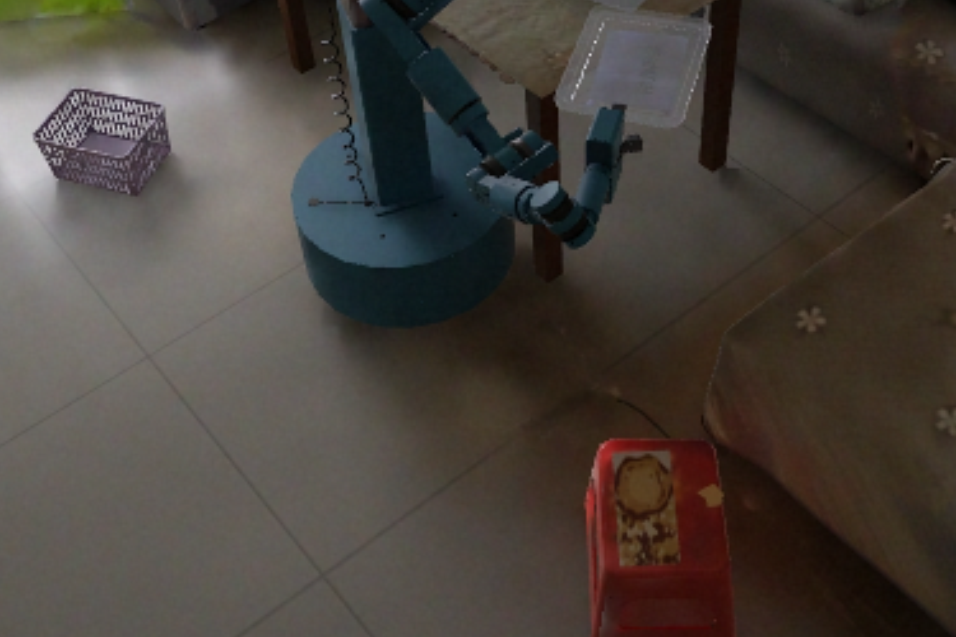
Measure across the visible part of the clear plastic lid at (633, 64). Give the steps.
True size ≈ 23.5 cm
Edges: (571, 54), (698, 75)
Apparent size = √((698 - 571)² + (75 - 54)²) = 129 px
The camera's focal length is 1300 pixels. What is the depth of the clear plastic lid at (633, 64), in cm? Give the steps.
Distance = focal length × true size / apparent size = 1300 × 23.5 / 129 = 236.8 cm
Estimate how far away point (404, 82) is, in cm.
295.4
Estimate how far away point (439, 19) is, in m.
2.971
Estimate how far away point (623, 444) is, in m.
2.666
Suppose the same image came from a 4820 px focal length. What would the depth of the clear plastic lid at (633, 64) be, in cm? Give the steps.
Distance = focal length × true size / apparent size = 4820 × 23.5 / 129 = 878.1 cm
